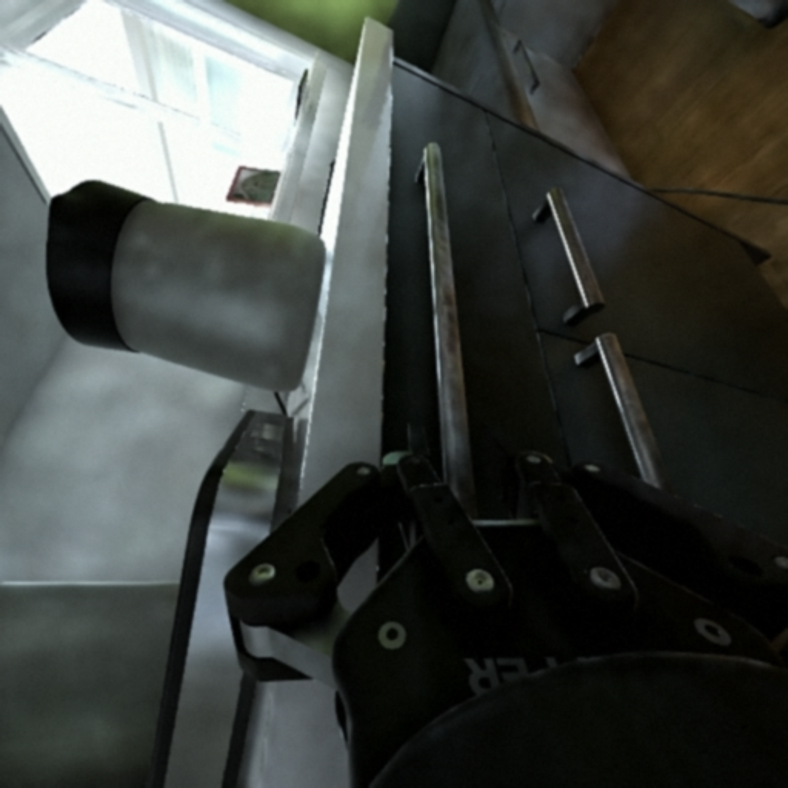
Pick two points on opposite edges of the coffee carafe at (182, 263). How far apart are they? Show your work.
True size ≈ 12.3 cm
Endpoints: (161, 358), (196, 206)
Size in pixels = √((196 − 161)² + (358 − 206)²) = 156 px
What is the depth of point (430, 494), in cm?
9.4
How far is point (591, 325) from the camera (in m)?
0.334
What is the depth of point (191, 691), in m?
0.145
